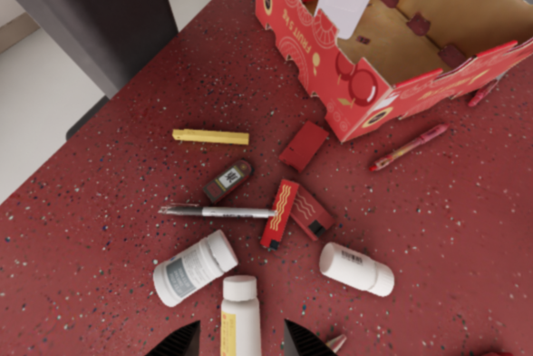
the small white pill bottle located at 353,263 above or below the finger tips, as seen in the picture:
Above.
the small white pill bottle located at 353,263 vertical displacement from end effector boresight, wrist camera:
Up: 3.6 cm.
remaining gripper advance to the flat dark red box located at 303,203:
7.4 cm.
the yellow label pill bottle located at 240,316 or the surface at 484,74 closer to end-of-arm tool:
The yellow label pill bottle located at 240,316.
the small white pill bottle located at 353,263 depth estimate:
17.2 cm.
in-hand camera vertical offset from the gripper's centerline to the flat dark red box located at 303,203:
Up: 9.1 cm.
